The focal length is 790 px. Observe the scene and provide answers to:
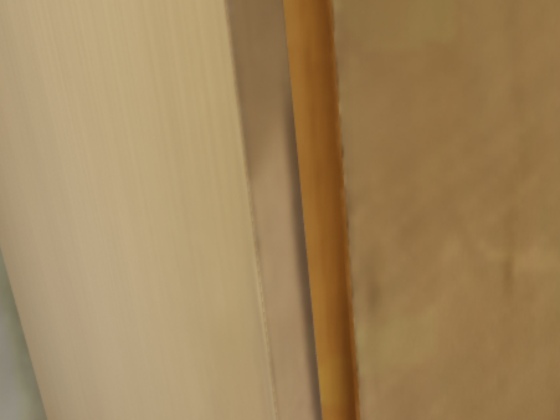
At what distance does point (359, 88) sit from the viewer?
24.1cm

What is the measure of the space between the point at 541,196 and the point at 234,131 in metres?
0.146

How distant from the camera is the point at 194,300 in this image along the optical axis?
290 millimetres

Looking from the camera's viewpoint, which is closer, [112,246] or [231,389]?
[231,389]

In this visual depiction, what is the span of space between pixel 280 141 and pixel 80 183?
0.187 m

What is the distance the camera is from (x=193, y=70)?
23.0cm

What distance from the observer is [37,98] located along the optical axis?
0.405 meters

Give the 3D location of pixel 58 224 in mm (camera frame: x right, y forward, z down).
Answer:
(-125, 452, 8)

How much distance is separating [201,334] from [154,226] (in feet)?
0.149

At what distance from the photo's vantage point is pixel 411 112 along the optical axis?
0.256m

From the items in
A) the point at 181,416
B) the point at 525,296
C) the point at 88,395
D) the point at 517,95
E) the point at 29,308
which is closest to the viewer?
the point at 517,95

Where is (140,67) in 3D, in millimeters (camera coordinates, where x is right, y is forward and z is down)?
(-47, 266, -48)

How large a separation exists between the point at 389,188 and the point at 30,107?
0.241 meters

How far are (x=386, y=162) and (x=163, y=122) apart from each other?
0.075 m

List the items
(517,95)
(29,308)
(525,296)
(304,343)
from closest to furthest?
(304,343) → (517,95) → (525,296) → (29,308)

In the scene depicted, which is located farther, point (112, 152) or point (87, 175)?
point (87, 175)

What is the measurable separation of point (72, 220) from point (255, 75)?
23.6 cm

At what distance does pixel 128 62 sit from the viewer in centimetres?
27.5

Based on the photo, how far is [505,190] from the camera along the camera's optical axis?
293 millimetres

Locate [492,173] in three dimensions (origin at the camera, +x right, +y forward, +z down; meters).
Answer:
(0.078, 0.286, -0.013)

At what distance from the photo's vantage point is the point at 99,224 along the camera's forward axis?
14.72 inches

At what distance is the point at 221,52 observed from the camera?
0.211 metres
